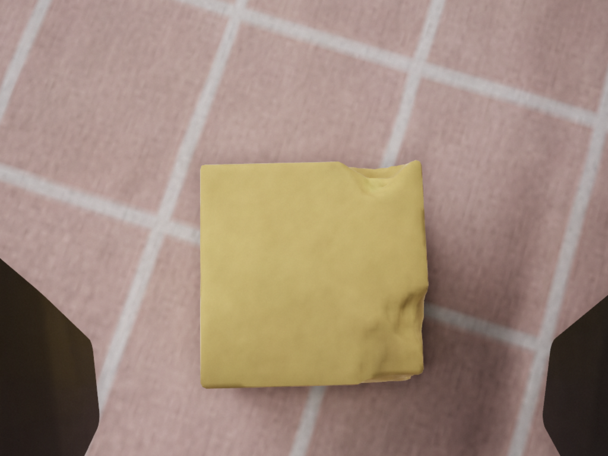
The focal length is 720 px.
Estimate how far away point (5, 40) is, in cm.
15.0
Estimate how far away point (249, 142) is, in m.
0.146
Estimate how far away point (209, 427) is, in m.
0.137
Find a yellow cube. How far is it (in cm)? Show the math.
Position in the image: (331, 311)
Opposite edges: (200, 276), (428, 271)
Span in the image = √((428 − 200)² + (276 − 271)²) = 228 px
Real span ≈ 3.3 cm
Depth = focal length × real span ÷ span in the image = 720 × 3.3 ÷ 228 = 10.4 cm
